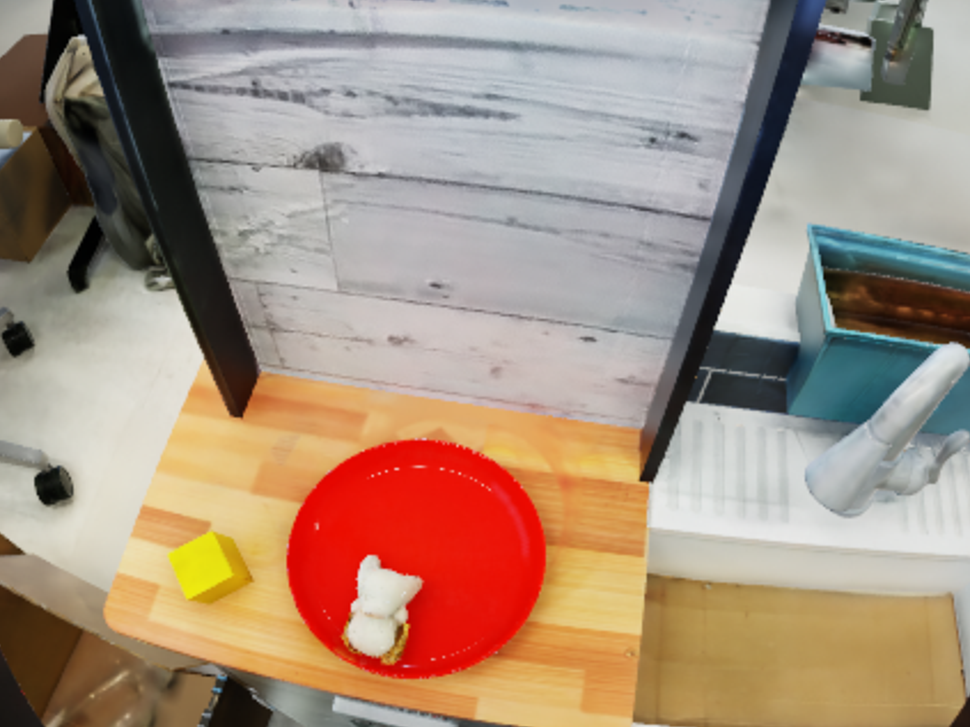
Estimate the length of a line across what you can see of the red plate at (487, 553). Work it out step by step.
Real size ≈ 18.4 cm
Edges: (287, 558), (545, 558)
Apparent size = 545 − 287 = 258 px
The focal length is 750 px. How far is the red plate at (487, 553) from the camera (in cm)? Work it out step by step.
Depth = focal length × real size / apparent size = 750 × 18.4 / 258 = 53.5 cm
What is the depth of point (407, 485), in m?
0.560
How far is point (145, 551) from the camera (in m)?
0.523
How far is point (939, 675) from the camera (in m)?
0.534
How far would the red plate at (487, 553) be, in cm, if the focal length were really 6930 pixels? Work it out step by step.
Depth = focal length × real size / apparent size = 6930 × 18.4 / 258 = 494.2 cm
